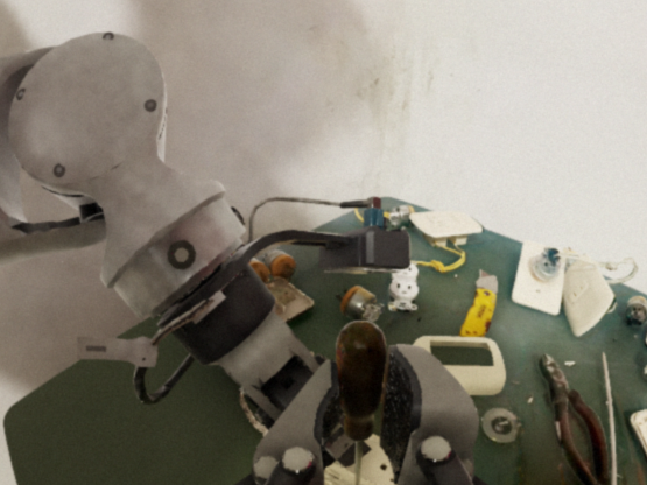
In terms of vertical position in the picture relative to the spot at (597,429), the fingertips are further up.
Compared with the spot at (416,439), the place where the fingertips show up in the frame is higher.
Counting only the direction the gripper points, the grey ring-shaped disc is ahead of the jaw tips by 3.8 cm.
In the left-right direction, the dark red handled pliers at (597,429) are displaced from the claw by 21.9 cm right.
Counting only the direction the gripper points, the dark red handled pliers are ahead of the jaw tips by 2.3 cm.
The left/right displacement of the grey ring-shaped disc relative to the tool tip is 11.4 cm right.
